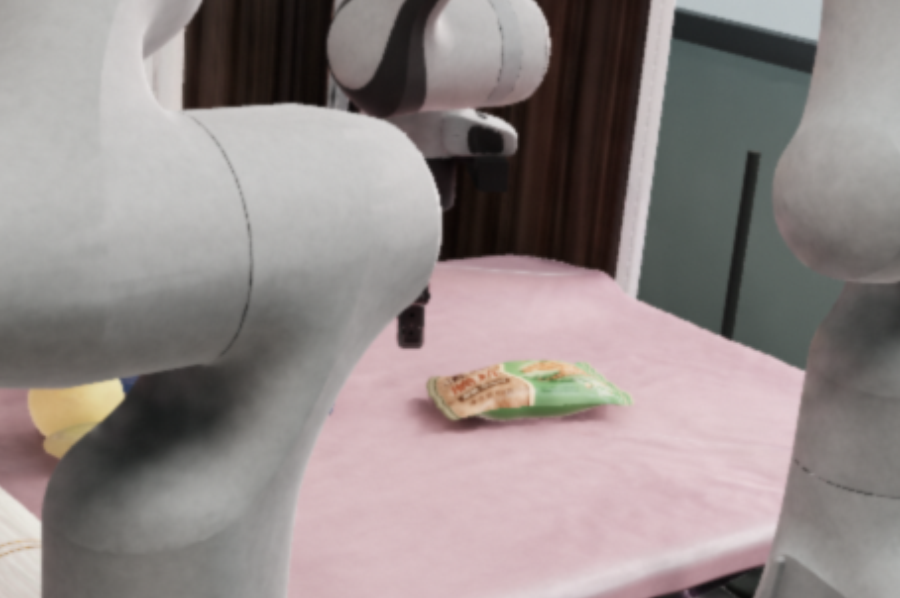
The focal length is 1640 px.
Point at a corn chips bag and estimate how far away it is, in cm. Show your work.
Location: (480, 397)
Opposite edges: (426, 390), (620, 390)
Apparent size = 620 - 426 = 194 px
Actual size: about 18.7 cm
Distance = focal length * actual size / apparent size = 1640 * 18.7 / 194 = 158.1 cm
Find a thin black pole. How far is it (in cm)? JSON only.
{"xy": [732, 280], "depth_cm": 292.6}
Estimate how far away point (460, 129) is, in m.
1.360
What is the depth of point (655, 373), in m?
1.668
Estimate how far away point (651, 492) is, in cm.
138.4
